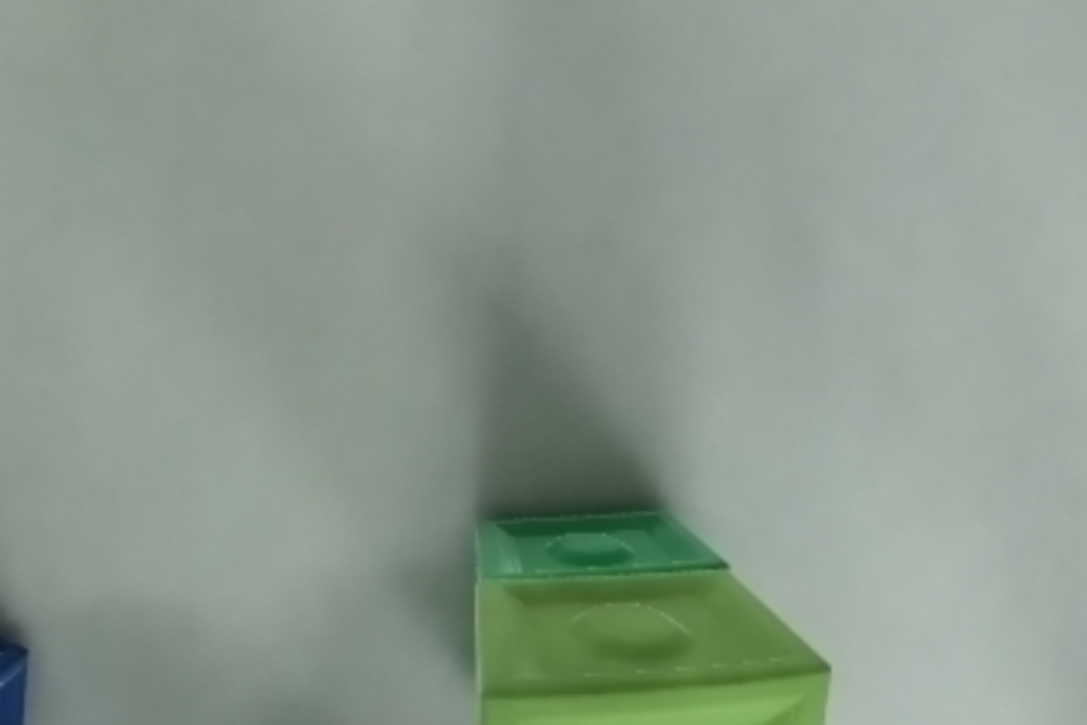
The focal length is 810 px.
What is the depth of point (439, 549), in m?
0.215
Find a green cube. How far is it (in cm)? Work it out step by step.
Pixel: (540, 549)
Edge pixels: (475, 552), (703, 539)
Apparent size = sqrt((703 - 475)^2 + (552 - 539)^2) = 228 px
Actual size: about 5.3 cm
Depth = focal length * actual size / apparent size = 810 * 5.3 / 228 = 18.8 cm
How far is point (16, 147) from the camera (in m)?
0.210
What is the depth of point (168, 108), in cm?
20.9
